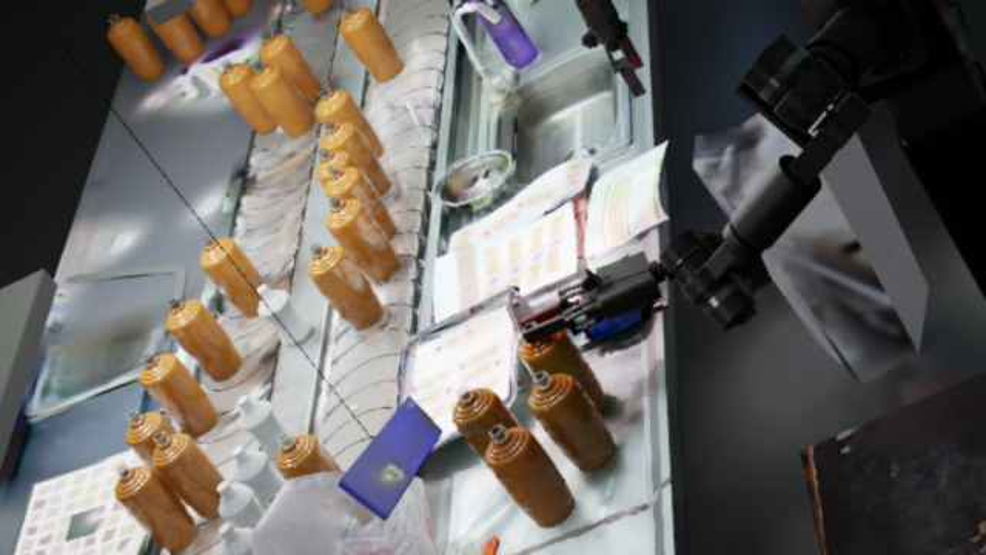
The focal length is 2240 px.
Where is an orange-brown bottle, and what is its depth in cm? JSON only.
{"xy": [174, 467], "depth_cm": 396.7}
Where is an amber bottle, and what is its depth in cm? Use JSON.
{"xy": [339, 281], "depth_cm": 419.5}
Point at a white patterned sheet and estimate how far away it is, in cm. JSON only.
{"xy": [549, 193], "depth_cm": 429.1}
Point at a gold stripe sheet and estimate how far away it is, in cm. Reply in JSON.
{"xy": [627, 184], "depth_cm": 417.1}
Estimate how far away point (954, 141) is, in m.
3.543
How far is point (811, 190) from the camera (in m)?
3.139
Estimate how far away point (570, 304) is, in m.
3.678
